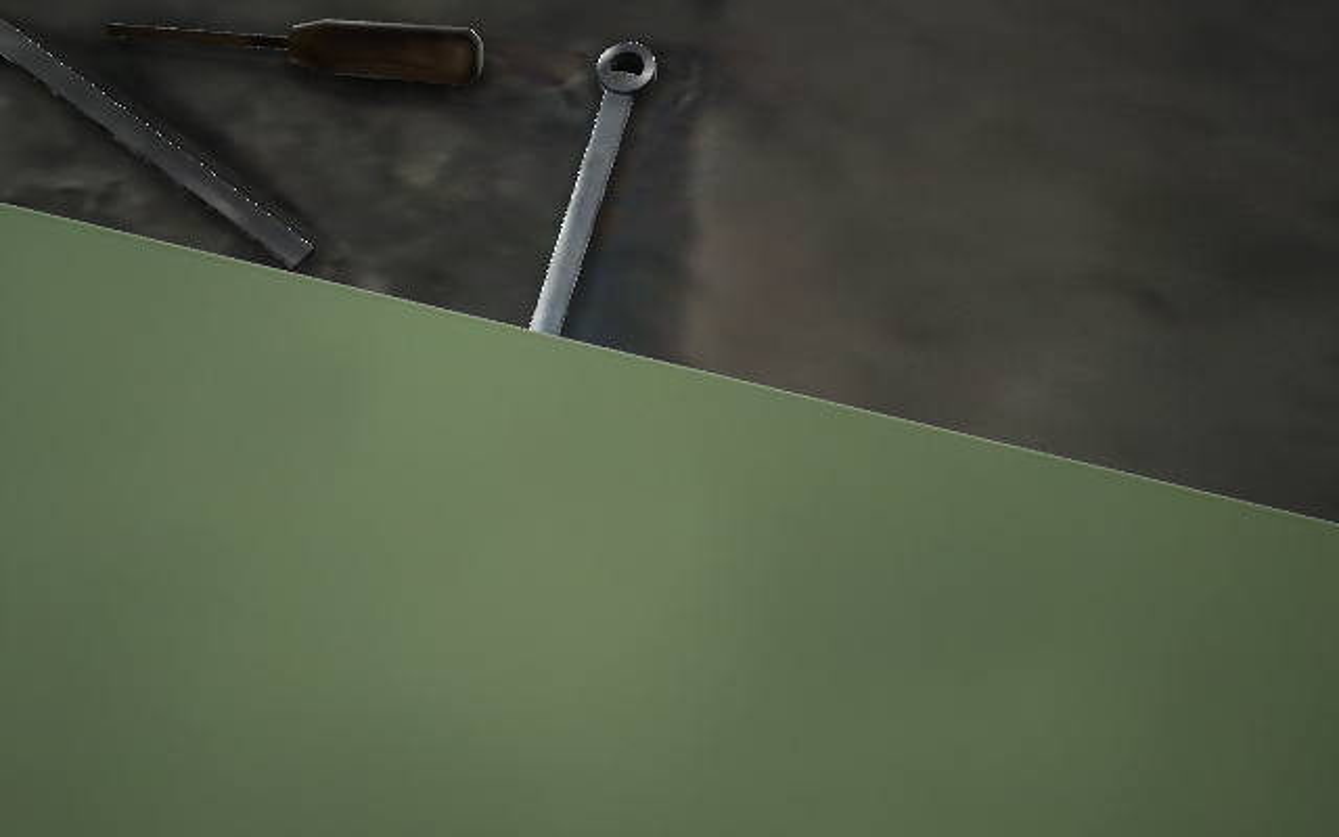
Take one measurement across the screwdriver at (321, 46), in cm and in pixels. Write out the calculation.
True span ≈ 17.5 cm
Edge pixels: (106, 32), (483, 58)
Span in the image = √((483 - 106)² + (58 - 32)²) = 378 px
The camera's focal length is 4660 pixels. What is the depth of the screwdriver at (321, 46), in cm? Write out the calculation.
Depth = focal length × true span / span in the image = 4660 × 17.5 / 378 = 215.7 cm
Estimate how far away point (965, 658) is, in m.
0.932
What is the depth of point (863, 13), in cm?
205.8
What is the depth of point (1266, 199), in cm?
198.0
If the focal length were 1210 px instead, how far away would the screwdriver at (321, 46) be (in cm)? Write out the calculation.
Depth = focal length × true span / span in the image = 1210 × 17.5 / 378 = 56.0 cm
